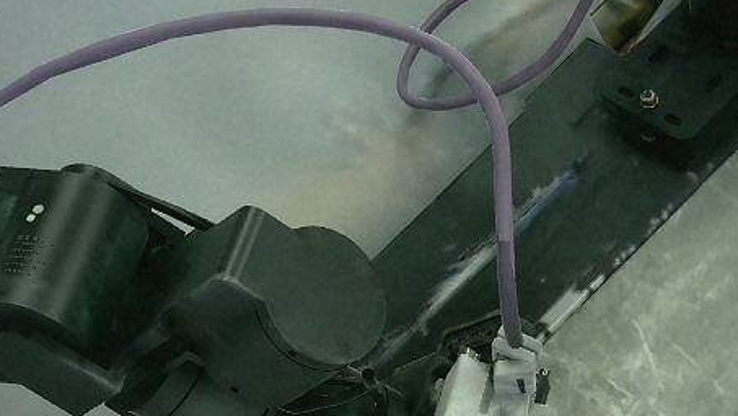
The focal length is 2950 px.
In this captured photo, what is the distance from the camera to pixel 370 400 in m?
1.20

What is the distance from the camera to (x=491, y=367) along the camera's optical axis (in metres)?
1.16

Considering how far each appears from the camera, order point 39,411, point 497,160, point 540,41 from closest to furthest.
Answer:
point 497,160
point 39,411
point 540,41

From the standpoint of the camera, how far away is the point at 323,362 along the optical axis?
111.4 cm

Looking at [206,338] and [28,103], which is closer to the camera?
[206,338]

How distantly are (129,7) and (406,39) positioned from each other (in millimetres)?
777

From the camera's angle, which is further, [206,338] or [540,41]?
[540,41]

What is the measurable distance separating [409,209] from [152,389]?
59.4cm

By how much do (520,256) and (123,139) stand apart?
0.27m

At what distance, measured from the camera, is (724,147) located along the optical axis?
174.9 centimetres

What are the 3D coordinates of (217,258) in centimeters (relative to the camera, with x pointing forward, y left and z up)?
(111.8, 5.7, -1.9)

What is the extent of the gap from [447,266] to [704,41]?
0.21 m

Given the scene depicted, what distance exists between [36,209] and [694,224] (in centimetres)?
64.4

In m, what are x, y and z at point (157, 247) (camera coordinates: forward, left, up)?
(1.190, 0.085, -0.016)

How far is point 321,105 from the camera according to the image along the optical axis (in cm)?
181.3

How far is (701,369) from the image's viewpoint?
1656mm

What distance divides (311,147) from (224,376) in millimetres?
657

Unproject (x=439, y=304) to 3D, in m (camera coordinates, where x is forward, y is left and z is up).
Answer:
(1.704, -0.040, -0.056)

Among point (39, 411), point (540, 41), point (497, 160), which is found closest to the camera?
point (497, 160)

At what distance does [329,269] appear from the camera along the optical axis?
44.58 inches

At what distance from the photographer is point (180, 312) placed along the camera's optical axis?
1133 millimetres

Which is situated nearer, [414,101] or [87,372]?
[87,372]

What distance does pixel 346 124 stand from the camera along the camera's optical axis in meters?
1.80
